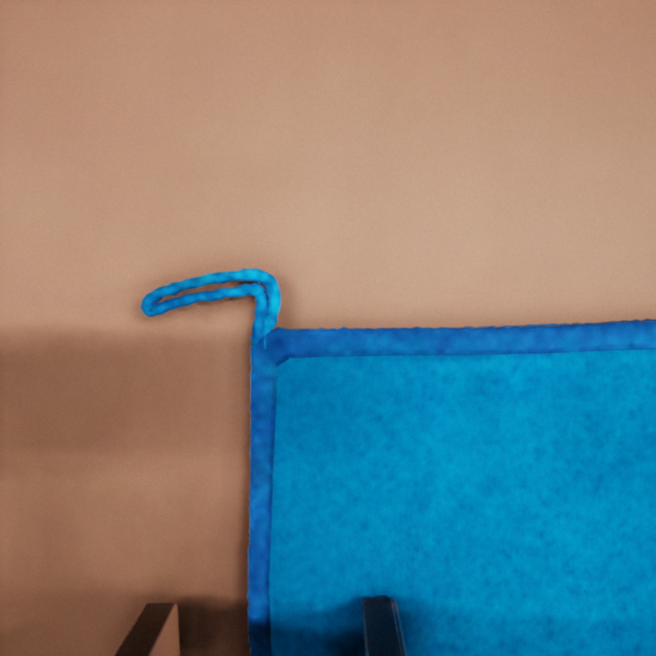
- the spot at (73, 200) distance from viewpoint: 15.1 centimetres
- the spot at (69, 189) depth value: 15.1 centimetres
- camera-to-spot at (405, 602) distance: 14.9 centimetres
- the spot at (606, 614) depth estimate: 15.2 centimetres
- spatial distance the spot at (73, 200) to the spot at (125, 580): 8.8 centimetres
